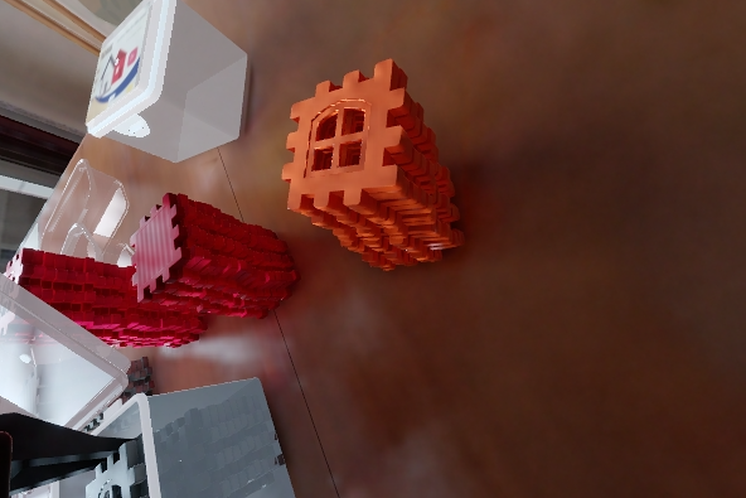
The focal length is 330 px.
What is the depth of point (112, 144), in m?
0.521
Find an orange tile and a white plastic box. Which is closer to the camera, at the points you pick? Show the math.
Orange tile: pixel (377, 162), depth: about 11.5 cm
White plastic box: pixel (170, 49), depth: about 26.5 cm
Depths: 11.5 < 26.5
Answer: orange tile
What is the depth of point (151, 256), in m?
0.197
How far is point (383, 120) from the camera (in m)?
0.116
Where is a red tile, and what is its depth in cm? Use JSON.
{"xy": [192, 236], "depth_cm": 18.8}
